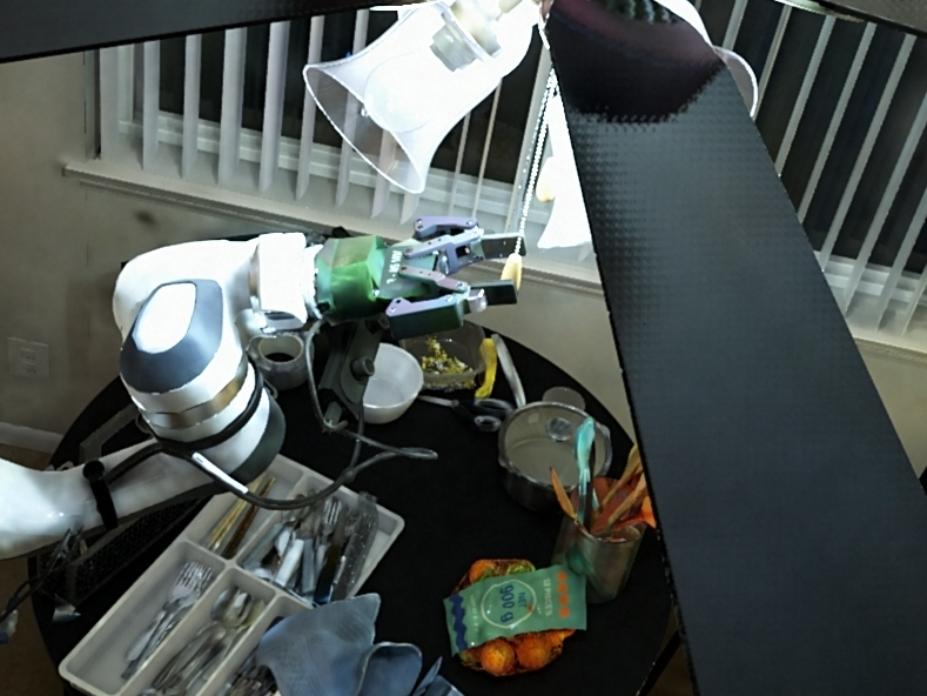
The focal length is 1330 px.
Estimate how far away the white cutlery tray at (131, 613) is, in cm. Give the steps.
Real size ≈ 20.7 cm
Edges: (146, 570), (244, 660)
Apparent size = √((244 − 146)² + (660 − 570)²) = 133 px
Distance from the camera = focal length × real size / apparent size = 1330 × 20.7 / 133 = 207.0 cm
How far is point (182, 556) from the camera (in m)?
2.09
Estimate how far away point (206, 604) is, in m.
2.02
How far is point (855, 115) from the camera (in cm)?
255.2
